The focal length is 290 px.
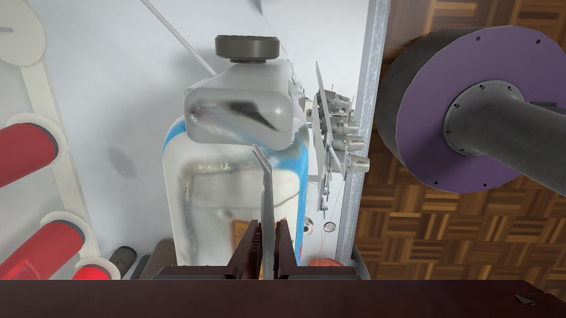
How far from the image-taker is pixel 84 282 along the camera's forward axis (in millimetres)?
83

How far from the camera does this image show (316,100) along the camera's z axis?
0.353 meters

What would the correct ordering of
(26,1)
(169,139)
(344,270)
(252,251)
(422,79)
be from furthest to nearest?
(422,79) → (26,1) → (169,139) → (252,251) → (344,270)

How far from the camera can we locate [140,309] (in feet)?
0.230

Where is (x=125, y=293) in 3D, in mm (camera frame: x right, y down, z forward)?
(-42, 36, 77)

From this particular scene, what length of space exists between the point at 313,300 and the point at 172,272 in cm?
4.9

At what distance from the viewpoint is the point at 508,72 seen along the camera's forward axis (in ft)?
2.926

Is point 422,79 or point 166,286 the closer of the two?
point 166,286

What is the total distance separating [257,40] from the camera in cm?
31.1

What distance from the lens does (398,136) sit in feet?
3.205

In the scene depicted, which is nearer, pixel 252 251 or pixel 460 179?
pixel 252 251

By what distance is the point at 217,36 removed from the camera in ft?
1.074

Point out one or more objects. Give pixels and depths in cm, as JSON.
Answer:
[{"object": "red thread cone", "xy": [51, 246], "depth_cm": 36.7}, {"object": "cream thread stand", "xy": [6, 22], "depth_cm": 30.9}, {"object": "sewing machine handwheel", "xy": [232, 48], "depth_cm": 31.4}]

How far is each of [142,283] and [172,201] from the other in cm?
13.6

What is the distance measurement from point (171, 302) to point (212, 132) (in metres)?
0.127

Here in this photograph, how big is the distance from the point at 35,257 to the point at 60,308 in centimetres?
37.7

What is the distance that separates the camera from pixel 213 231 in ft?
0.688

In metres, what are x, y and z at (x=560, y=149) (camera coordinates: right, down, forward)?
(0.579, -0.020, 0.605)
